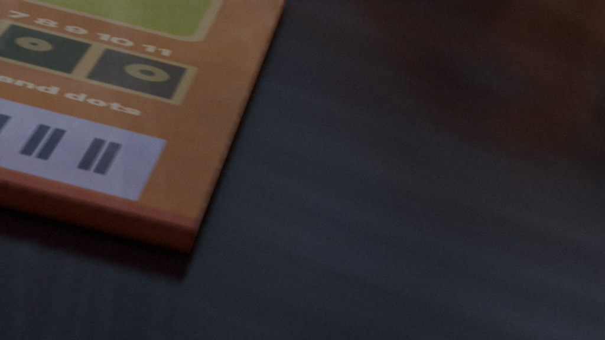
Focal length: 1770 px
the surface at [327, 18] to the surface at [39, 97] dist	0.152 m
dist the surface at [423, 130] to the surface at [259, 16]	0.066 m
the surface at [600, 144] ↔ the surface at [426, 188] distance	0.080 m
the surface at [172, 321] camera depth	0.332 m
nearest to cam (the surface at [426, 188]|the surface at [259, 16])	the surface at [426, 188]
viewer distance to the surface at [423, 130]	0.463 m
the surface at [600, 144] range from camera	0.485 m
